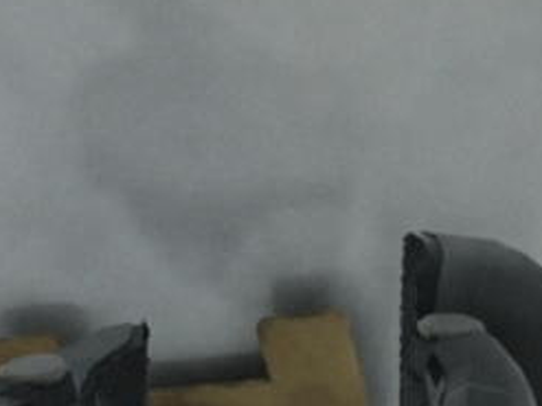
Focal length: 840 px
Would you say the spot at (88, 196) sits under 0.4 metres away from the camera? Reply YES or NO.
YES
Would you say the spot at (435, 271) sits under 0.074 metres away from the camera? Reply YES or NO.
NO
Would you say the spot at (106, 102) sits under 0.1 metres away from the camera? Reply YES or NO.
NO
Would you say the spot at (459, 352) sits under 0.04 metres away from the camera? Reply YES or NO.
NO
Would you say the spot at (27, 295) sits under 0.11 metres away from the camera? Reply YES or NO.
NO
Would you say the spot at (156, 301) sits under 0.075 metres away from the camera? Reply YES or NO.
NO
